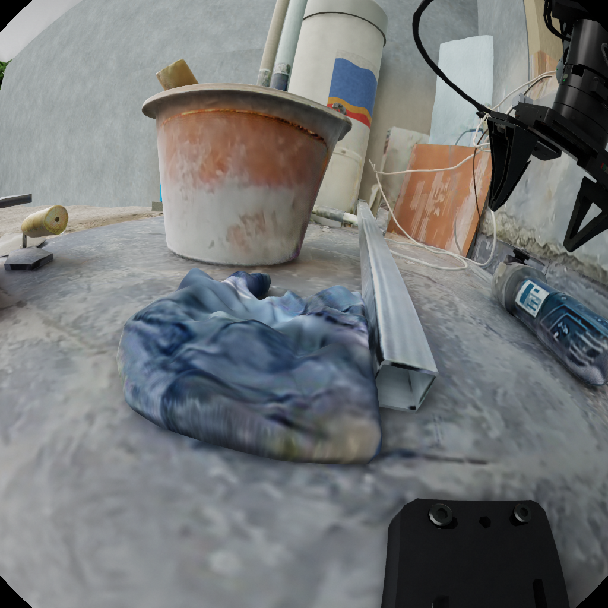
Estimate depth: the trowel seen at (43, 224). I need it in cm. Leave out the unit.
19.8

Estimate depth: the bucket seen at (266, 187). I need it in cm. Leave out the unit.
27.7

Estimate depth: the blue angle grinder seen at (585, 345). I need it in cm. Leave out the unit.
16.6

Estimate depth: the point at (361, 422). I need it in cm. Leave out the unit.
9.6

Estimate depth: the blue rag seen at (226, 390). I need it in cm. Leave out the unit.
9.7

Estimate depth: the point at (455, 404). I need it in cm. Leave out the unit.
14.3

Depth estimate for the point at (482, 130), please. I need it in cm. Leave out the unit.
73.6

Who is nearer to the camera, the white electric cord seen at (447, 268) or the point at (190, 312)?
point at (190, 312)

